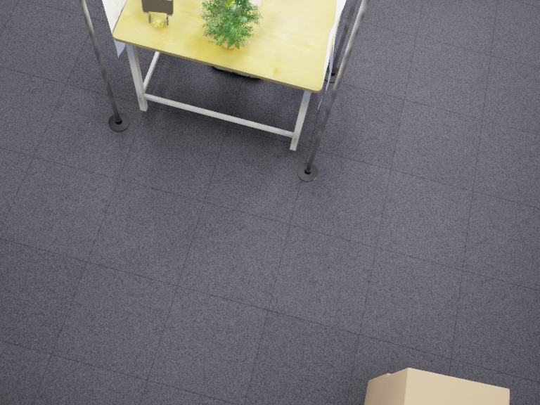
Input: If you stretched a string from the point at [269, 323] straight to the point at [41, 323], how long would it be?
Output: 3.8 ft
Input: Distance, the point at [216, 256] to the point at [52, 266]?
Output: 2.8 ft
Input: Let me know how far beyond the point at [52, 266] the point at [368, 89] sits along the viewing direction.
Output: 1.9 ft
Input: Give the depth of the point at [157, 212] relative to the camera.
Output: 11.0 ft
Input: Estimate the camera's range to the point at [182, 355].
Output: 10.1 ft
